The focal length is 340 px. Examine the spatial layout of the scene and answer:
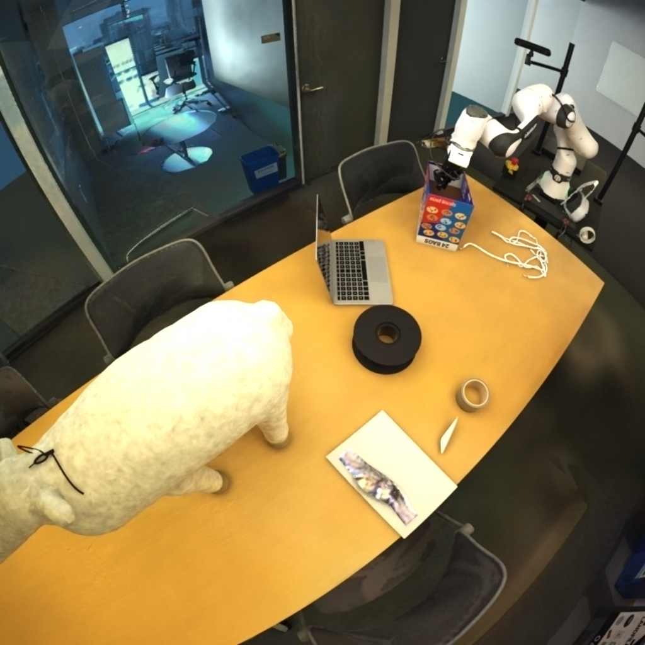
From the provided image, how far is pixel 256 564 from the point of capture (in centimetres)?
66.7

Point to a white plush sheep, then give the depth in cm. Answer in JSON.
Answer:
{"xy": [159, 404], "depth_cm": 47.1}

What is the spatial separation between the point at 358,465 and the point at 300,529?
22.1cm

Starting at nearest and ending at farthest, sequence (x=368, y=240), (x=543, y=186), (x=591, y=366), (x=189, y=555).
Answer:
(x=189, y=555)
(x=368, y=240)
(x=543, y=186)
(x=591, y=366)

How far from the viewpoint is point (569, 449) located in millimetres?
1662

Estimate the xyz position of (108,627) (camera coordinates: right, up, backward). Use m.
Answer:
(-0.598, -0.851, -0.515)

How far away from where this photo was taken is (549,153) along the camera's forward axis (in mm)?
1621

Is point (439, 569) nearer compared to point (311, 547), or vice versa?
point (311, 547)

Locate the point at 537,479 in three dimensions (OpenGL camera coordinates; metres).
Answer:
(1.302, -0.951, -1.587)

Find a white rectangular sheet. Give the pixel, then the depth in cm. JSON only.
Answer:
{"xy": [426, 487], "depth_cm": 76.2}

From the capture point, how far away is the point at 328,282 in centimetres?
101.6

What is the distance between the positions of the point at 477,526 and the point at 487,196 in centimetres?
173.8

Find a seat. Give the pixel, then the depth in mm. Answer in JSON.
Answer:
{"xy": [448, 623], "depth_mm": 479}

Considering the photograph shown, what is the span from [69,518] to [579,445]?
2.522 metres

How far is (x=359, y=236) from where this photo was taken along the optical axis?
1239 mm

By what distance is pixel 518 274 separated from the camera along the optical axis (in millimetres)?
1145

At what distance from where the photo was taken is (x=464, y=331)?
3.329 ft

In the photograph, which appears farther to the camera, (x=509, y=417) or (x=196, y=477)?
(x=509, y=417)

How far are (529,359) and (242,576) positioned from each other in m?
1.055

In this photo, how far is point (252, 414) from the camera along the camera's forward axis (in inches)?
22.33
